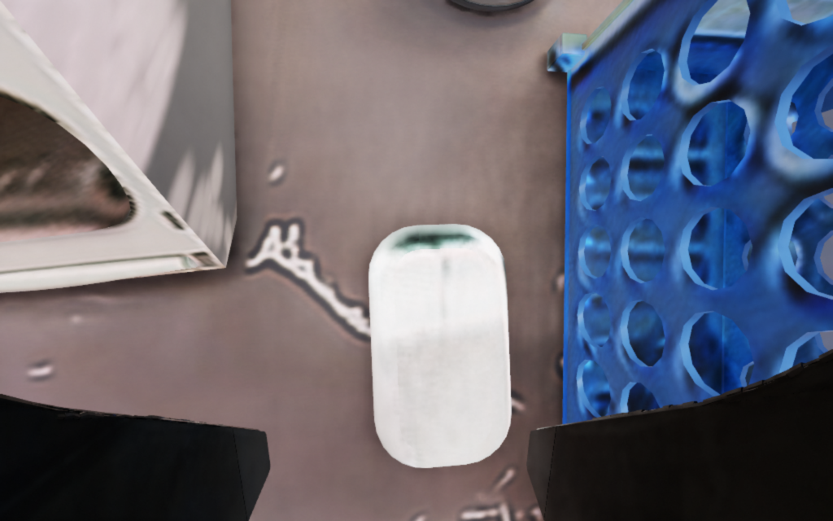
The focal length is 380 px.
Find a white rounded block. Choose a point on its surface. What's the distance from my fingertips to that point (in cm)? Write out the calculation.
Where the fingertips would meet: pixel (396, 423), depth ~ 9.5 cm
White rounded block: pixel (421, 408), depth ~ 15.7 cm
Forward = object depth - fingertip depth = 15.7 - 9.5 = 6.2 cm
Right of the fingertips ~ 0.7 cm
Down from the fingertips ~ 2.1 cm
Distance = sqrt(forward**2 + right**2 + down**2) = sqrt(6.2**2 + 0.7**2 + 2.1**2) = 6.6 cm
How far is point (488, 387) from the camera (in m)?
0.160
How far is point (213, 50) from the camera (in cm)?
15.3
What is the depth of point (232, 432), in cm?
7.7
